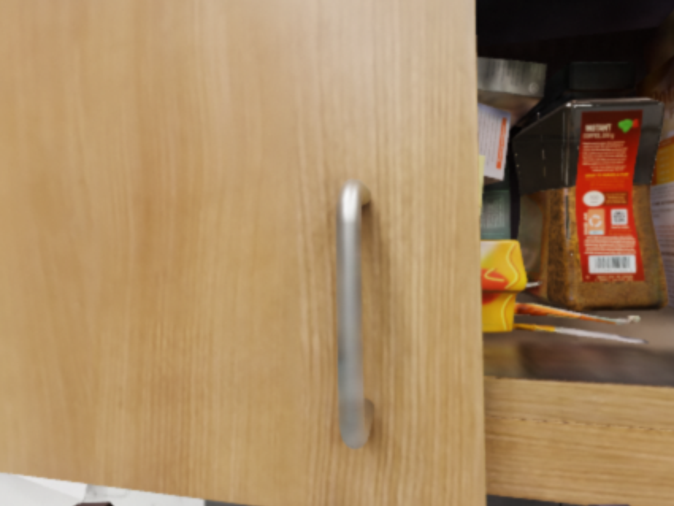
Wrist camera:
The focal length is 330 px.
What's the camera depth reading for the instant coffee jar at pixel column 614, row 156? Somewhere near 26.7 cm.
i need the depth for the surface at column 527, row 103 It's roughly 28.6 cm from the lens.
What's the length of the vector from the surface at column 527, row 103 to the instant coffee jar at pixel column 614, row 156? Roughly 8.9 cm in a straight line.
Given 30 cm, is the surface at column 305, row 338 nearer the camera than that? Yes.
Can you estimate how far the surface at column 305, row 338 is from the surface at column 21, row 489? Best guess: 108.6 cm.
Would the surface at column 2, row 233 be farther from the viewpoint than the surface at column 21, row 489? No.
